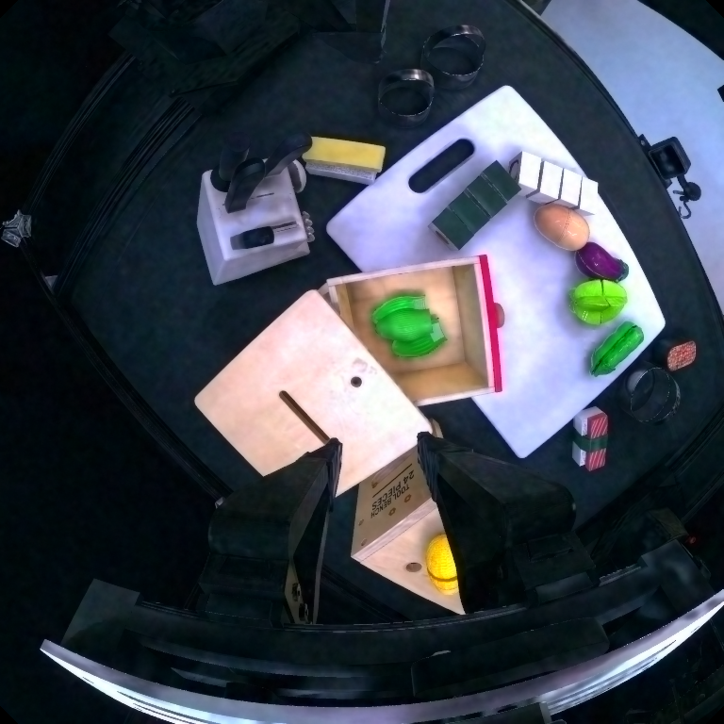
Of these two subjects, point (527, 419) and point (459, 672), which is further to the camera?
point (527, 419)

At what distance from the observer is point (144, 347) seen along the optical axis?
1.275 feet

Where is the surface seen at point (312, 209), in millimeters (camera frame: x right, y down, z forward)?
(-52, -159, 334)

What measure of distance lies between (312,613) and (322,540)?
27mm

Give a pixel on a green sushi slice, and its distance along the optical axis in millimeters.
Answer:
(463, 205), 283 millimeters

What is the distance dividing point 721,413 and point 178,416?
0.87 meters

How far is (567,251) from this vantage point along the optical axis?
318 millimetres

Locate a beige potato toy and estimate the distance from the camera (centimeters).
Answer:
(575, 222), 27.1 centimeters

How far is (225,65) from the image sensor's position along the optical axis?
0.809 feet

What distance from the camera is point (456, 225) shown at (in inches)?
11.33

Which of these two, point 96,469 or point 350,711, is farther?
point 96,469

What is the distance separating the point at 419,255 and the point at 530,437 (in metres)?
0.25

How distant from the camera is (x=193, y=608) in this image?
26.2 cm

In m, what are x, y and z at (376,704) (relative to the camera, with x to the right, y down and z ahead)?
(0.021, 0.499, 0.323)

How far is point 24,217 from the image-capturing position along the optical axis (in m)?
0.33

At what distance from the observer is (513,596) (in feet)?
0.20

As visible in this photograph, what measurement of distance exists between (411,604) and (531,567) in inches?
22.58

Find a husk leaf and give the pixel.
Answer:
[413,346]

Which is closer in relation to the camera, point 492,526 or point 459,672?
point 459,672

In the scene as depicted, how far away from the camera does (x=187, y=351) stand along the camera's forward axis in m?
0.39

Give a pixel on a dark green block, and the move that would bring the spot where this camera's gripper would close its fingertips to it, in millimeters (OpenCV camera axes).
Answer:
(495, 172), offset (117, -212, 123)
